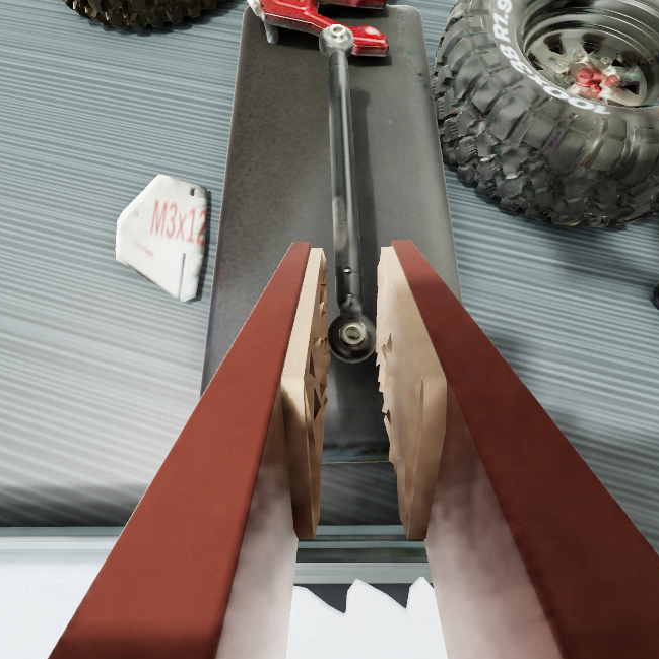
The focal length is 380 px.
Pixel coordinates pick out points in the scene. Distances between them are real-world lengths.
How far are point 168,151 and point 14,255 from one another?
0.066 meters

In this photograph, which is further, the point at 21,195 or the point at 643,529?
the point at 21,195

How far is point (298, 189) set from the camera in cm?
11.4

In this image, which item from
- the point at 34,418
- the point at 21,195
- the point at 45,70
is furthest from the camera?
the point at 45,70

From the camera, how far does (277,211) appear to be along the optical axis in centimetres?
11.2

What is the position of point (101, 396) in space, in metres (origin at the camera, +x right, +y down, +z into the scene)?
(-0.069, 0.020, 0.116)

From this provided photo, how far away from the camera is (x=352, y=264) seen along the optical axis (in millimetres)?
76

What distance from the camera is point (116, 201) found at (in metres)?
0.138

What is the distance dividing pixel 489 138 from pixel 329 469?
108 mm

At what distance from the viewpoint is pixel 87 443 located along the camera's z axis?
0.367 feet

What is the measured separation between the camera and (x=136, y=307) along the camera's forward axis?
0.125 m

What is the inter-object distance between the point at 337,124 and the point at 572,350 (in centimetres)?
9.5

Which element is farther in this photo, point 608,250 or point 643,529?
point 608,250

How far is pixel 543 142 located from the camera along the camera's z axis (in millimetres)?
99

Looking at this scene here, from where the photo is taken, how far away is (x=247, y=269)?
0.348ft

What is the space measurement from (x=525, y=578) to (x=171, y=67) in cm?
20.6

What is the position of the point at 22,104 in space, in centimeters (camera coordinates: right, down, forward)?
(-13.0, -9.6, 15.6)
